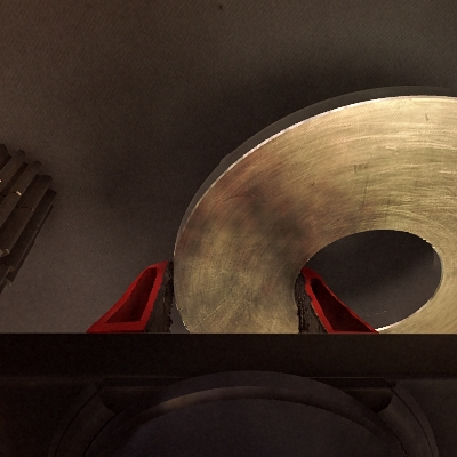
1. Estimate the left/right move needed to align the gripper with the metal gear at pixel (40,202). In m, please. Answer in JSON. Count right as positive.
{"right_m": -0.085}
2. To center the gripper's aim on the metal gear at pixel (40,202), which vertical direction in the camera picture? Answer in JSON.
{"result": "up"}
